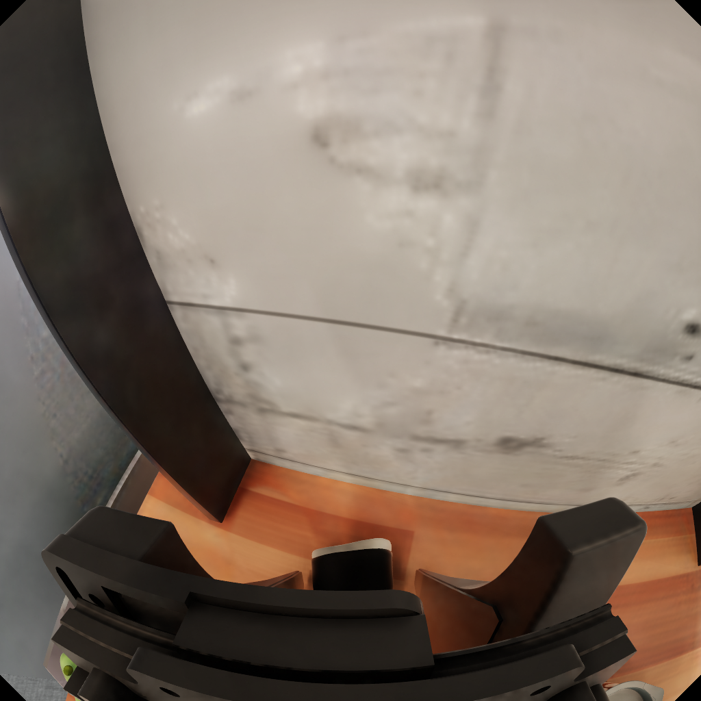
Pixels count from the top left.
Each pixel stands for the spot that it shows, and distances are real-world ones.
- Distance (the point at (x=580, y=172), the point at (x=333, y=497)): 17.7 centimetres
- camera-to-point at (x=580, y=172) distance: 4.4 centimetres
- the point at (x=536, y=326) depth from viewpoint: 7.1 centimetres
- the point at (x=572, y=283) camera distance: 6.0 centimetres
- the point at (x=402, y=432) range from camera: 12.1 centimetres
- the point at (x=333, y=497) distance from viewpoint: 17.0 centimetres
